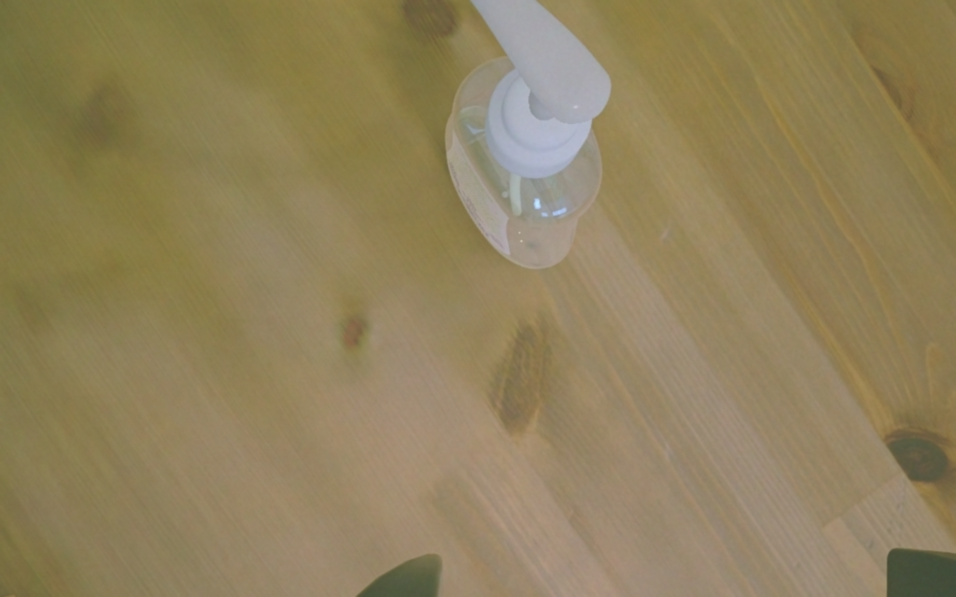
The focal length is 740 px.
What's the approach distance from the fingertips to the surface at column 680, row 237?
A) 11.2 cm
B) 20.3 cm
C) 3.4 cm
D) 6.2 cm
B) 20.3 cm
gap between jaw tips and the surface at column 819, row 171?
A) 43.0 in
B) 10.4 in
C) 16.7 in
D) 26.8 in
B) 10.4 in
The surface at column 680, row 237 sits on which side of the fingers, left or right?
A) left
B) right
B) right
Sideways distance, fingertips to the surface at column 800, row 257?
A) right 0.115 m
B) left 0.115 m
A) right 0.115 m
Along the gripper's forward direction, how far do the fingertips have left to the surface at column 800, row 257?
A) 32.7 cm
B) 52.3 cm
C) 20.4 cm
C) 20.4 cm
